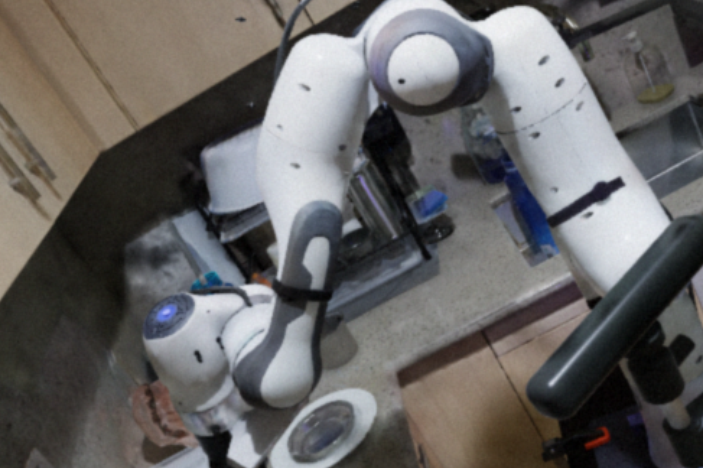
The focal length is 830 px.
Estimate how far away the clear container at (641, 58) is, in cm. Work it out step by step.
Actual size ≈ 17.6 cm
Edges: (631, 31), (659, 102)
Apparent size = √((659 - 631)² + (102 - 31)²) = 76 px
Depth = focal length · actual size / apparent size = 830 · 17.6 / 76 = 192.2 cm
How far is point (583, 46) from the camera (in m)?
1.76
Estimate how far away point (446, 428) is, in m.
1.73
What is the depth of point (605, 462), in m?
1.24
